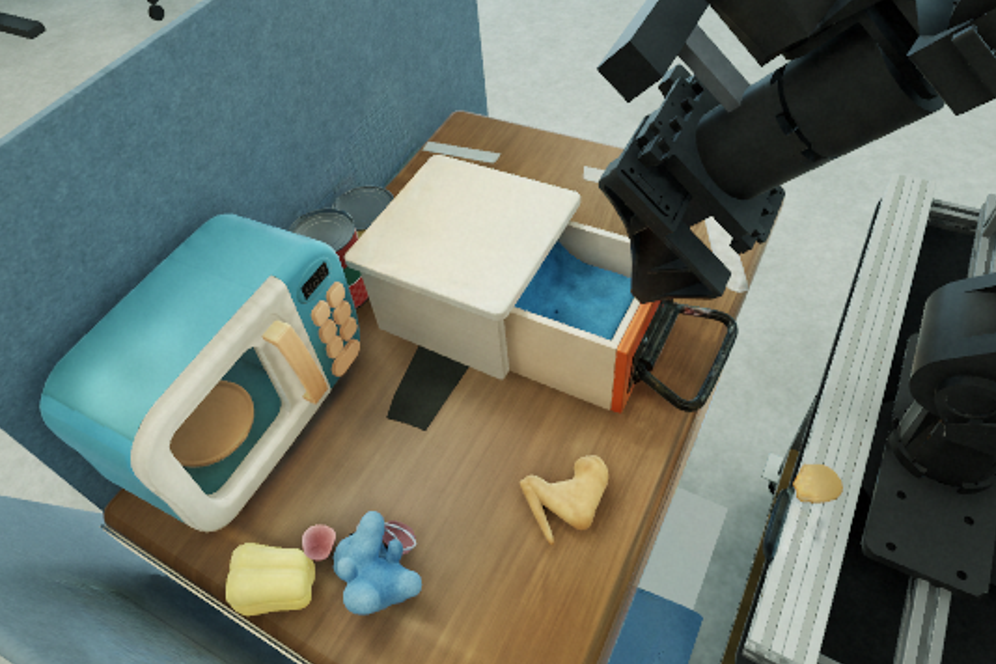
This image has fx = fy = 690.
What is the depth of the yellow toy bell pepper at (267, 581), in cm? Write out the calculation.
Real size ~ 5.7 cm
Endpoints: (227, 576), (311, 587)
Size in pixels = sqrt((311 - 227)**2 + (587 - 576)**2) = 85 px
Distance from the camera = focal length * real size / size in pixels = 690 * 5.7 / 85 = 46.3 cm
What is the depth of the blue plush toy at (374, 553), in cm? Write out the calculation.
Real size ~ 6.2 cm
Endpoints: (363, 516), (390, 605)
Size in pixels = sqrt((390 - 363)**2 + (605 - 516)**2) = 93 px
Distance from the camera = focal length * real size / size in pixels = 690 * 6.2 / 93 = 46.0 cm
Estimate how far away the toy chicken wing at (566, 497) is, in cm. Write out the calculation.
Real size ~ 6.0 cm
Endpoints: (533, 512), (607, 480)
Size in pixels = sqrt((607 - 533)**2 + (512 - 480)**2) = 81 px
Distance from the camera = focal length * real size / size in pixels = 690 * 6.0 / 81 = 51.1 cm
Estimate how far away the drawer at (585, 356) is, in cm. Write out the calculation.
Real size ~ 17.6 cm
Endpoints: (507, 359), (729, 353)
Size in pixels = sqrt((729 - 507)**2 + (359 - 353)**2) = 222 px
Distance from the camera = focal length * real size / size in pixels = 690 * 17.6 / 222 = 54.7 cm
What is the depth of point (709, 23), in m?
2.121
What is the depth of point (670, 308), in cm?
56.6
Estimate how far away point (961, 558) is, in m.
0.445
